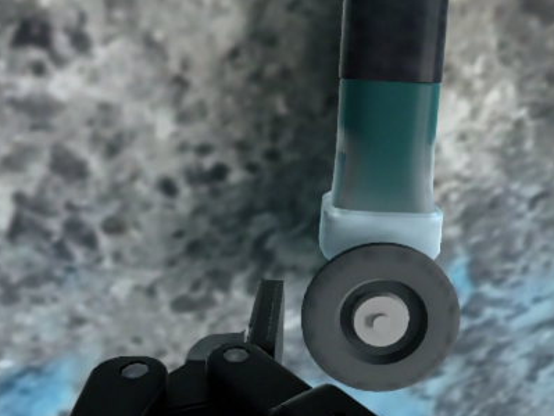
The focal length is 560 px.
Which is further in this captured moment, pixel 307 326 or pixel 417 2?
pixel 307 326

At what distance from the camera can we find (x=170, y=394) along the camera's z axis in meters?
0.111

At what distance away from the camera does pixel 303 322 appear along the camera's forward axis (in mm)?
292

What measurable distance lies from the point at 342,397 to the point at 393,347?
21.3cm

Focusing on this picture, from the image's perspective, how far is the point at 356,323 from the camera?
29.0 cm

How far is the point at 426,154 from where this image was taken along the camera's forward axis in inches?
11.02

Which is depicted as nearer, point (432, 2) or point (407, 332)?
point (432, 2)

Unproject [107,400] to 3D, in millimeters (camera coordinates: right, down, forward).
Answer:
(-28, 33, 100)

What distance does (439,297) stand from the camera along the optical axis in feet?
0.924

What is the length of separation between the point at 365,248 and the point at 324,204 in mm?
38

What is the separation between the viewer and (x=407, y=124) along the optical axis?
272 millimetres

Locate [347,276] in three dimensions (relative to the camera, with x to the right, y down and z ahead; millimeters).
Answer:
(36, 34, 282)

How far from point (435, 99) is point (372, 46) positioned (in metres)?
0.042

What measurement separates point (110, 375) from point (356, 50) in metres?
0.205

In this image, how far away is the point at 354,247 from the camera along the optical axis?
283mm

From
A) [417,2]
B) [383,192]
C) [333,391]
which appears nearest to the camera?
[333,391]

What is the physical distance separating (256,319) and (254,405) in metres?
0.035

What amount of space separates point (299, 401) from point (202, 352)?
3.7 centimetres

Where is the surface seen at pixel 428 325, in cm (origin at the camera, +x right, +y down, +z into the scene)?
(7.8, 6.0, 28.6)

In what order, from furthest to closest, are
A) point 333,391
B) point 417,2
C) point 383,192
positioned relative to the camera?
1. point 383,192
2. point 417,2
3. point 333,391

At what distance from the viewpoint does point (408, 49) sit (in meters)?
0.262

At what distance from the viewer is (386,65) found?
0.265 m

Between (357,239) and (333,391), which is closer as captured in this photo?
(333,391)
